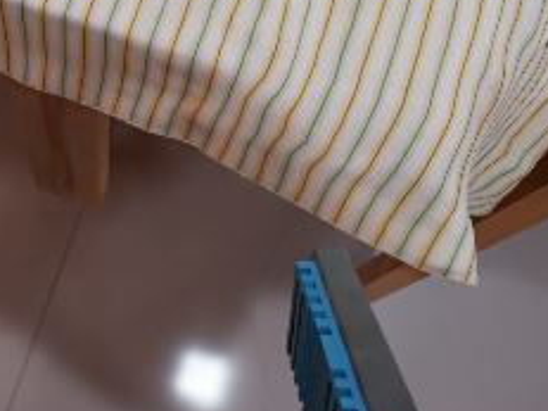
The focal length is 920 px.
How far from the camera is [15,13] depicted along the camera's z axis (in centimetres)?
37.9

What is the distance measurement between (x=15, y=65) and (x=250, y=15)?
12.1cm

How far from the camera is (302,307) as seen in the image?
166mm

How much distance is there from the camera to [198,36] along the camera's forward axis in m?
0.377

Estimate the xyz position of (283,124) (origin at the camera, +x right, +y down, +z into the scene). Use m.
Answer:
(0.003, -0.033, 0.383)

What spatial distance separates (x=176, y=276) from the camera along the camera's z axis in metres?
1.114

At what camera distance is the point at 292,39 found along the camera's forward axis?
0.379 meters

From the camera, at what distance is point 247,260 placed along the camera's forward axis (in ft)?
3.721

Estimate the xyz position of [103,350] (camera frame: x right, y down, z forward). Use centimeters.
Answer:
(-20.0, 17.0, 107.8)

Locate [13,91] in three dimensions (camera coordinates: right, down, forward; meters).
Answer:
(-0.226, -0.099, 0.777)

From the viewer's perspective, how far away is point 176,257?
1.119 metres

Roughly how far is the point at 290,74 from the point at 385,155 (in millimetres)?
50

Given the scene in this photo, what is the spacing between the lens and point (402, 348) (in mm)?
1142

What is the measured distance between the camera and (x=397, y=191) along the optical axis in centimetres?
38.9
